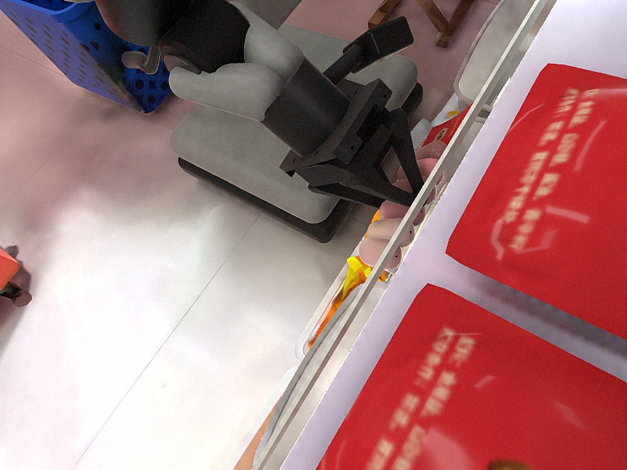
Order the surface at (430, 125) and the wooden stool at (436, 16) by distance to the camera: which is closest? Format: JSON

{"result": "surface at (430, 125)"}

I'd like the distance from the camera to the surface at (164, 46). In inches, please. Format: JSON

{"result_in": 10.9}

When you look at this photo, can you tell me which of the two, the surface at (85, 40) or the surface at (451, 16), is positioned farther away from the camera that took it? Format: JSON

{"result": "surface at (451, 16)"}

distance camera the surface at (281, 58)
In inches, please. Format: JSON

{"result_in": 10.8}

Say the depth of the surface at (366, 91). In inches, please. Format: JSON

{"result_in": 11.0}

